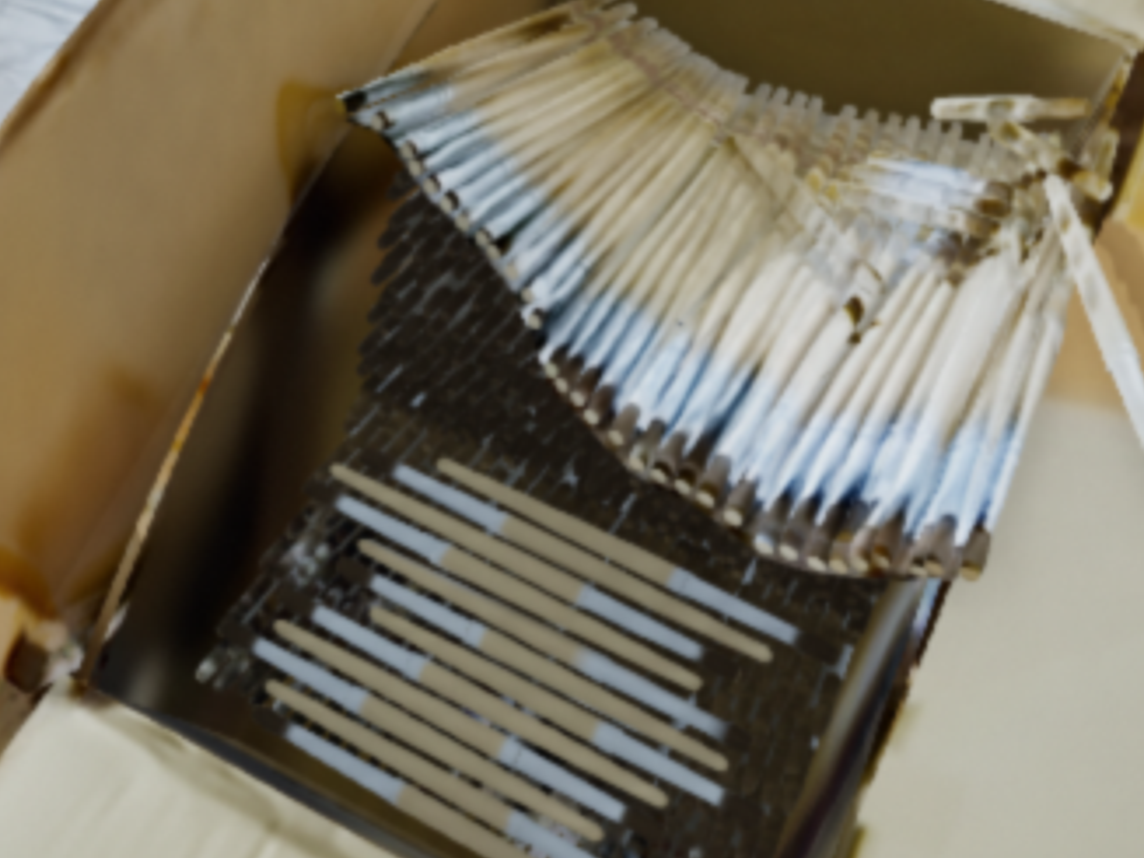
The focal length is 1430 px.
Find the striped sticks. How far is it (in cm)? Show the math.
Location: (585, 667)
Edges: (360, 540), (748, 746)
Span in pixels = √((748 − 360)² + (746 − 540)²) = 439 px
True span ≈ 12.9 cm
Distance from the camera = focal length × true span / span in pixels = 1430 × 12.9 / 439 = 42.0 cm
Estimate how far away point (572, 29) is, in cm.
47.8
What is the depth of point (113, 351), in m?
0.36
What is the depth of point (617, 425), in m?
0.37
